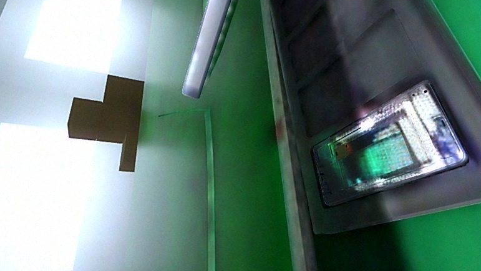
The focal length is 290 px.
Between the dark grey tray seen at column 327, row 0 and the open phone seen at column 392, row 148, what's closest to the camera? The open phone is the nearer one.
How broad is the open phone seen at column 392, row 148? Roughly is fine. 3 in or so.
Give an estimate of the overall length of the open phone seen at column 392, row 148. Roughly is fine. It comes to about 6 in.
